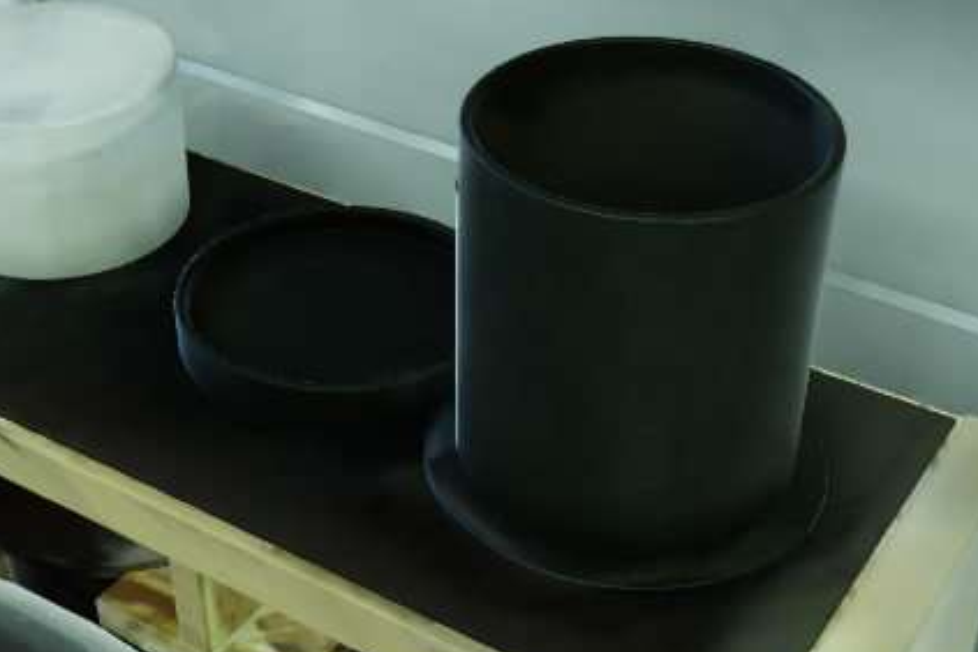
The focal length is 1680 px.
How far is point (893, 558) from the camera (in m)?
0.320
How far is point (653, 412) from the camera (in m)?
0.294
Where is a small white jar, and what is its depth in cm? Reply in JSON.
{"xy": [61, 156], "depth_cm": 37.6}
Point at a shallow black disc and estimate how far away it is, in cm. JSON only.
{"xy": [384, 278], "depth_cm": 38.7}
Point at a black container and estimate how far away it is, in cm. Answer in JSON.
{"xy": [639, 352], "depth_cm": 28.6}
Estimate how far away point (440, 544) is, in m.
0.324
